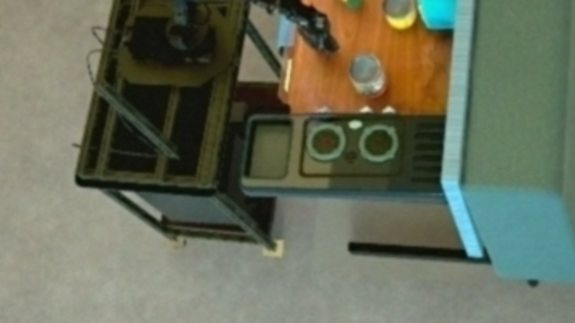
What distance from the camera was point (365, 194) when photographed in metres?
2.291

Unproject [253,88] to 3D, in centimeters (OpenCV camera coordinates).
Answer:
(-9.3, -20.2, 306.4)

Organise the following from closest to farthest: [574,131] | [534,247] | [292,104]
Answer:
[574,131] < [534,247] < [292,104]

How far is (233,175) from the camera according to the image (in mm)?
2698

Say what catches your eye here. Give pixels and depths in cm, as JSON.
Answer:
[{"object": "toy stove", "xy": [348, 157], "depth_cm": 232.2}]

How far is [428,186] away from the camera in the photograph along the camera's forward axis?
2254 millimetres

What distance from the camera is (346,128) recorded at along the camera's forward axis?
2344 millimetres

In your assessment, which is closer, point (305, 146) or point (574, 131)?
point (574, 131)

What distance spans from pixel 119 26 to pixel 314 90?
0.549 meters

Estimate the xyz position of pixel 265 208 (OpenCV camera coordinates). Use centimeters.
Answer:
(-6.0, 12.6, 294.1)

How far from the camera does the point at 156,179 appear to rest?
96.84 inches

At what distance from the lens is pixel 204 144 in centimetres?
245.5

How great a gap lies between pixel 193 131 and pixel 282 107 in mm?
238

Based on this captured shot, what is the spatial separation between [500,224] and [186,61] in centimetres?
81.1

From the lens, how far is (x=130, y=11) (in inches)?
103.18

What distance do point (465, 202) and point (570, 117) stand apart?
0.828 feet

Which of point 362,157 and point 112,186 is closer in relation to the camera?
point 362,157

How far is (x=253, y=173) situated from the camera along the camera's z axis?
94.55 inches
